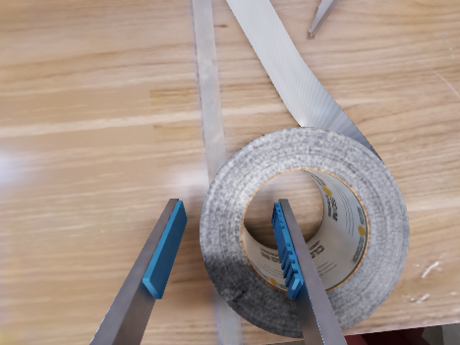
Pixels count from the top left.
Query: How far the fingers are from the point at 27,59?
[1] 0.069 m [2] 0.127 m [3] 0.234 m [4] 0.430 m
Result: 3
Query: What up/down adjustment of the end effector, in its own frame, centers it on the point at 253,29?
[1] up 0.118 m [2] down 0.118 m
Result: 1
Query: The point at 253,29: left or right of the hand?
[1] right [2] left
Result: 1
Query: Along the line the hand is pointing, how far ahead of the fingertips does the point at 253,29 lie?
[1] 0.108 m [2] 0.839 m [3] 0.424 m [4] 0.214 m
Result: 1
